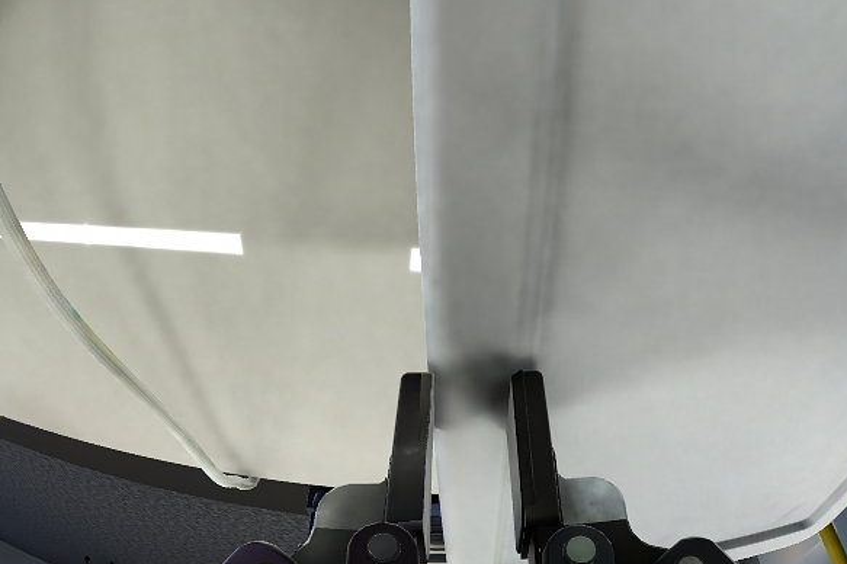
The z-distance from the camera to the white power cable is 15.4 centimeters.
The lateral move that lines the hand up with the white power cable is 19.0 centimeters left.
